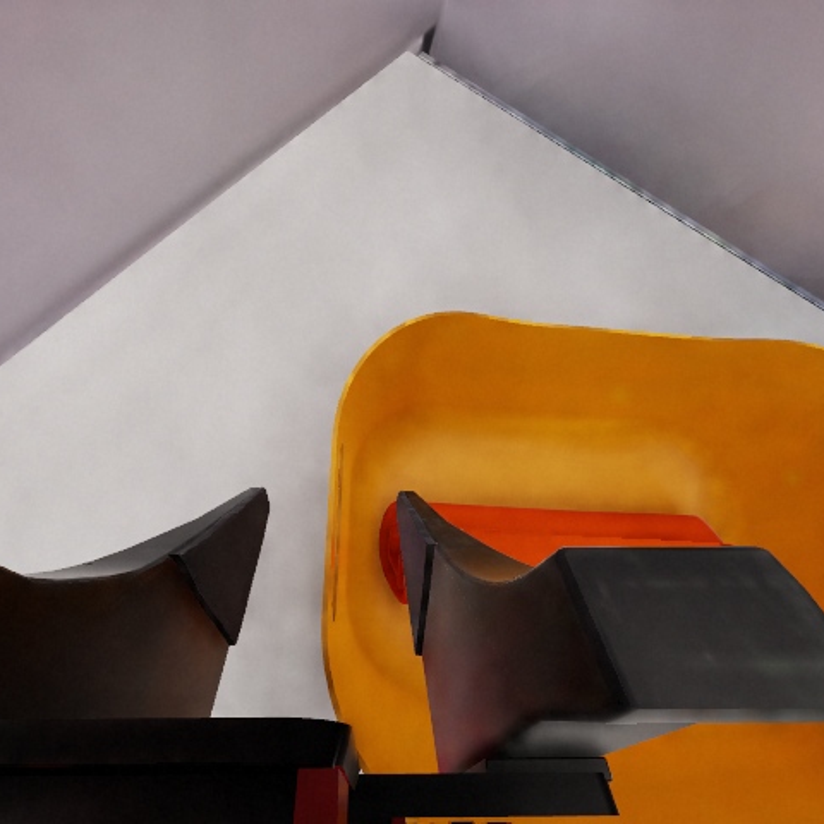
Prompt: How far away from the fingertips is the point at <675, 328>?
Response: 38.8 cm from the fingertips.

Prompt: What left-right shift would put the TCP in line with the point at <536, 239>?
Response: Maybe 17.7 cm right.

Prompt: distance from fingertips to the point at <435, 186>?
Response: Estimated at 35.7 cm.

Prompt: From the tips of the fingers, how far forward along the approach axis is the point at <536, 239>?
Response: I'd say 30.5 cm.

